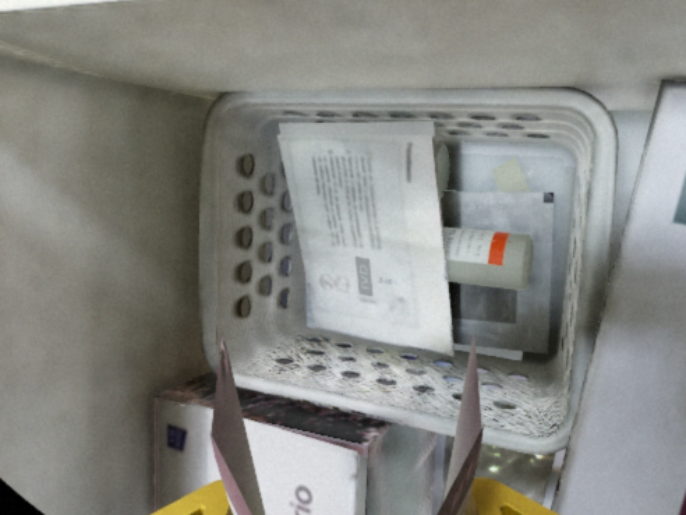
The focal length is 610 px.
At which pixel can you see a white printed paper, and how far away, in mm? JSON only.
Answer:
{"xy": [346, 243], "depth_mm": 276}

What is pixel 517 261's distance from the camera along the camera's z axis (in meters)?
0.240

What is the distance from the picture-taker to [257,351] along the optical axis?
0.285 meters

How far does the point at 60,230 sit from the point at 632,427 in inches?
7.85

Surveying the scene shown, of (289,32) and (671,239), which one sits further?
(671,239)

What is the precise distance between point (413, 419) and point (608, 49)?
0.147 metres

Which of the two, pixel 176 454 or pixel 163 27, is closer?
pixel 163 27

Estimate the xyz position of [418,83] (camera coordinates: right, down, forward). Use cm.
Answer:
(2.6, -5.8, 20.4)

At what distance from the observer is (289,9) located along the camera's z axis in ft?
0.385

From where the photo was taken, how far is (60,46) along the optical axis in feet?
0.560

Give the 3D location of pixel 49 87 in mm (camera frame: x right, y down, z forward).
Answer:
(-97, -56, 207)

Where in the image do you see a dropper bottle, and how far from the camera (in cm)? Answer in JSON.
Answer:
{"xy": [508, 256], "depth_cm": 24.2}

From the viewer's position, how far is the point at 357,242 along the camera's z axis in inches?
10.70

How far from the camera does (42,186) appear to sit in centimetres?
20.8

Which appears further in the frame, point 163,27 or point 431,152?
point 431,152

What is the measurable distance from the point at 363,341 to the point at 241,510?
23.4 cm

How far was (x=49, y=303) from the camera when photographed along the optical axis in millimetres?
215

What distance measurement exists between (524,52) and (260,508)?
117 millimetres

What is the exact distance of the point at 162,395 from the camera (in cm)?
26.0
